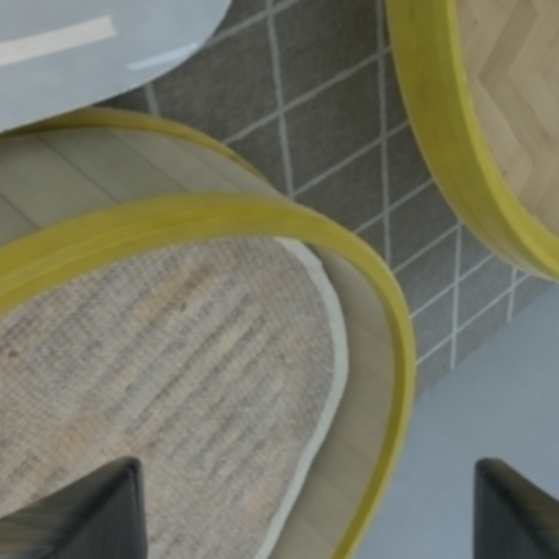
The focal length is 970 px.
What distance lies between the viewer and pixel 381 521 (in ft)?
1.590

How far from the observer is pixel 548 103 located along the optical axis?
0.328m

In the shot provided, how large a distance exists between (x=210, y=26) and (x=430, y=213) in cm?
20.4

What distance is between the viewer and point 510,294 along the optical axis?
1.782ft

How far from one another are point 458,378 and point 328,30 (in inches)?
10.39

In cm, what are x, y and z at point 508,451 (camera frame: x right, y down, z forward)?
(12.0, 9.0, 50.3)

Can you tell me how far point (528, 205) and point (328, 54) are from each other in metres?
0.088

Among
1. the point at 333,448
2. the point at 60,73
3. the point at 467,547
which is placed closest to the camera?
the point at 60,73

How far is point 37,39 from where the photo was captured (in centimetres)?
24.2

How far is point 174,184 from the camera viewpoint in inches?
9.96

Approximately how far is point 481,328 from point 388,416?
0.610ft

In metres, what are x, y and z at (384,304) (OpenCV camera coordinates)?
(0.035, 0.008, 0.319)

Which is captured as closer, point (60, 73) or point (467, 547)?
point (60, 73)

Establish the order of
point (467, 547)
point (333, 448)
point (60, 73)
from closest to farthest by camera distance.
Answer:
point (60, 73) < point (333, 448) < point (467, 547)

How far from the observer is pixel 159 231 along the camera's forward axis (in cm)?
22.7

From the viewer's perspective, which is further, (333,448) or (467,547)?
(467,547)

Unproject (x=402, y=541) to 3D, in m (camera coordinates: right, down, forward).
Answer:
(0.060, 0.128, 0.476)

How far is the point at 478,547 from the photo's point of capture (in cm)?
17.0

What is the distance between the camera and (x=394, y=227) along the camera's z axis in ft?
1.397

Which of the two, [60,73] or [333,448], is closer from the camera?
[60,73]

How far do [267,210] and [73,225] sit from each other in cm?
5.4

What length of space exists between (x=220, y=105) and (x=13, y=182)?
0.320 ft

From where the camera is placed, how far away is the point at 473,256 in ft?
1.606
